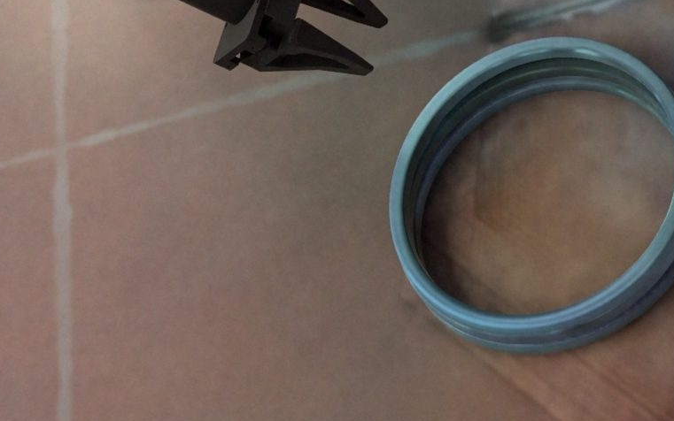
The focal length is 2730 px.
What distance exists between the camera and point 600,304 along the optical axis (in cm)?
216.7

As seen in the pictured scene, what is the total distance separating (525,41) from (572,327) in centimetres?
26.3

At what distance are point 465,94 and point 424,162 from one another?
0.07 m

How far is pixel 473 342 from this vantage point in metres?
2.24

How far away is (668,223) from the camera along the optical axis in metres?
2.17

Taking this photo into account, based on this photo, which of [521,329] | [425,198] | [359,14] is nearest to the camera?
[359,14]

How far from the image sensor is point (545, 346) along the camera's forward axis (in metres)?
2.21

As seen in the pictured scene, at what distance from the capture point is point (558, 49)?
2280 mm

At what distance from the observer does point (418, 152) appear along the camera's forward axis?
230.4 centimetres

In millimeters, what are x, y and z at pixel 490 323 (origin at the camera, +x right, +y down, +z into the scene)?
(124, 91, 2199)

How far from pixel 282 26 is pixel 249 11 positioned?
0.03 metres

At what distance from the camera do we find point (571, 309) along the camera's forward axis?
2176 millimetres

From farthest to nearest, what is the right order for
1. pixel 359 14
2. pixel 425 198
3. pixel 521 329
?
pixel 425 198 → pixel 521 329 → pixel 359 14

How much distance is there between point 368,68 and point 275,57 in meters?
0.07

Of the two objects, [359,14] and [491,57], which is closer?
[359,14]

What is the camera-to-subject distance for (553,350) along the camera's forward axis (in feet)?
7.26

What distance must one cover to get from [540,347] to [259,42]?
0.48 meters

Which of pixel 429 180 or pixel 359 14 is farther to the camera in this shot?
pixel 429 180

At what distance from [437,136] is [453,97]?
0.04 m

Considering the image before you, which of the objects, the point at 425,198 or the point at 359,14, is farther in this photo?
the point at 425,198

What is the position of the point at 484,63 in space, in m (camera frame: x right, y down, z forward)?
(0.124, -0.124, 2.302)

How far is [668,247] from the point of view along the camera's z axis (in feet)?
7.12

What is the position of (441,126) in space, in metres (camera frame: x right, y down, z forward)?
(0.089, -0.071, 2.319)
